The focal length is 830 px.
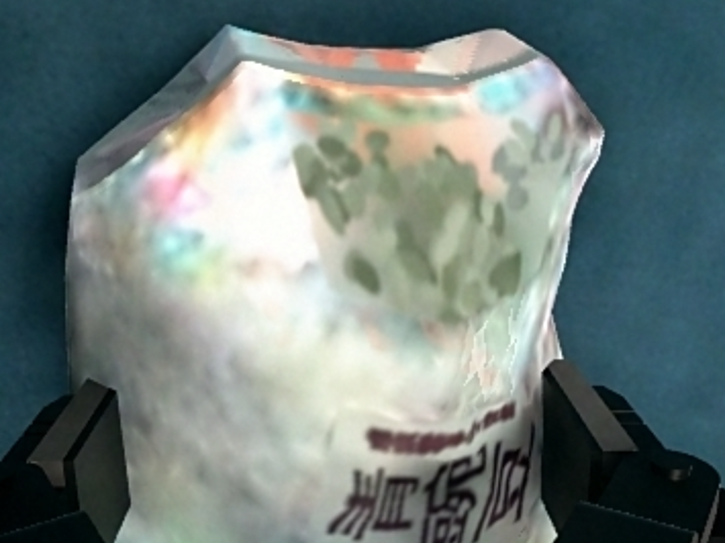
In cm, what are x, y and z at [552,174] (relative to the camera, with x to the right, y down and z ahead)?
(3.0, -1.6, 13.3)

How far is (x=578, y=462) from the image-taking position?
0.396 feet

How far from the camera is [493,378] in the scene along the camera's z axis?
12.3cm

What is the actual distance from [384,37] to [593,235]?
0.059 m

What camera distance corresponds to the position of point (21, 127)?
162 mm

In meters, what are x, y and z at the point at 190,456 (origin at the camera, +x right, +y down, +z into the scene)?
(-0.026, 0.028, 0.126)

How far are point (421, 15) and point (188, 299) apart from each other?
0.075m

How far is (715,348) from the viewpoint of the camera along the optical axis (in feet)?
0.589

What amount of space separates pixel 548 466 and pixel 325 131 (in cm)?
6.6

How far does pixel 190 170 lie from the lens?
12.6cm

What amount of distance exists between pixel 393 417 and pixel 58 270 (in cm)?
9.1

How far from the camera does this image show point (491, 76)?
0.129m

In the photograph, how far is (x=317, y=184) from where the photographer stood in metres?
0.120

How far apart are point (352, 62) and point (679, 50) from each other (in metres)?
0.068

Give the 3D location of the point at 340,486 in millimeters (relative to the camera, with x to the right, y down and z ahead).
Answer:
(-3, 30, 115)

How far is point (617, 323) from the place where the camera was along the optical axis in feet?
0.582

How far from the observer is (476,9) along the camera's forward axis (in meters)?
0.159
